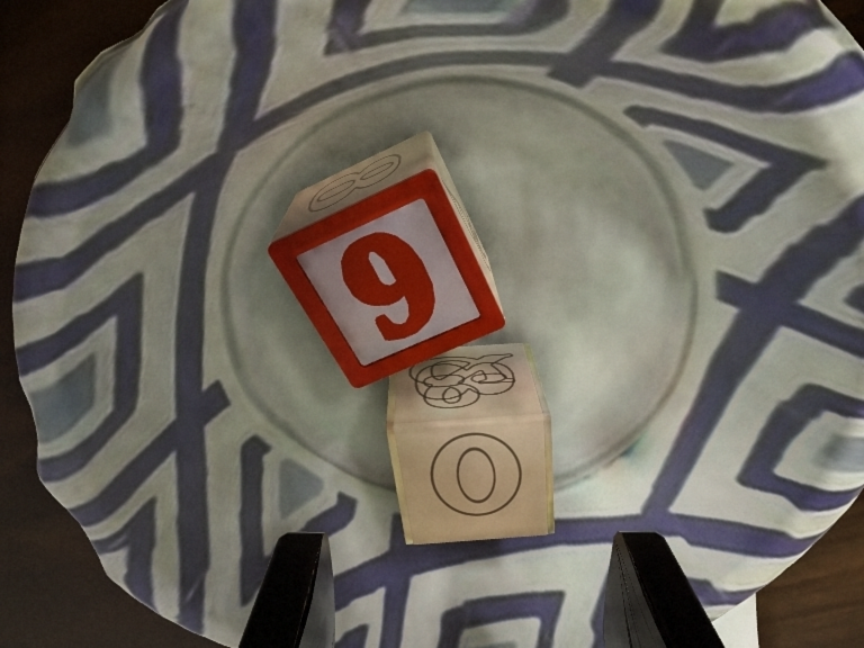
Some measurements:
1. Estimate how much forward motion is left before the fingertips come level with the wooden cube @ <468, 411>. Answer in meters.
~0.027 m
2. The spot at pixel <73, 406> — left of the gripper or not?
yes
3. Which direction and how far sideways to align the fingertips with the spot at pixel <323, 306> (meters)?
0.023 m left
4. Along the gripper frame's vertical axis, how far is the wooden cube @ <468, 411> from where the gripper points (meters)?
0.015 m up
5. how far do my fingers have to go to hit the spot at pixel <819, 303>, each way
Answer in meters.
0.059 m right, 0.038 m up and 0.021 m forward
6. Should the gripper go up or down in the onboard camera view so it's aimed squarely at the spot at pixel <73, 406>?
up
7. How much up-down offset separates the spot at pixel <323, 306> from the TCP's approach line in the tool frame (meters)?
0.038 m up
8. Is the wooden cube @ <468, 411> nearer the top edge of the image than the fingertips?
yes
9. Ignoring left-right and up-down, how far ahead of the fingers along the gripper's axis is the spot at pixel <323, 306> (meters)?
~0.018 m
